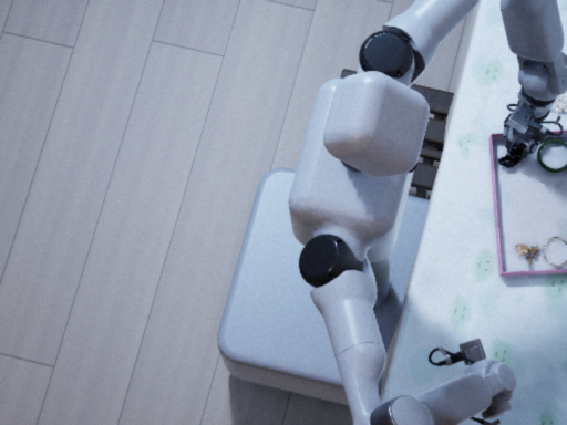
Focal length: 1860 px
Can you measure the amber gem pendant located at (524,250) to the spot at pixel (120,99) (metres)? 1.23 m
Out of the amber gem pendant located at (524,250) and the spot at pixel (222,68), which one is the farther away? the spot at pixel (222,68)
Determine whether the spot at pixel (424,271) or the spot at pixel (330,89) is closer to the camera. the spot at pixel (330,89)
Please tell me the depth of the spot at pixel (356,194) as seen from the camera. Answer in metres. 3.33 m
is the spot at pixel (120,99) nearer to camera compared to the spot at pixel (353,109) no
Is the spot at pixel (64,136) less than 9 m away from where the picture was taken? yes
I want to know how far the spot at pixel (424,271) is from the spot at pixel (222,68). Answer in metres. 0.99 m
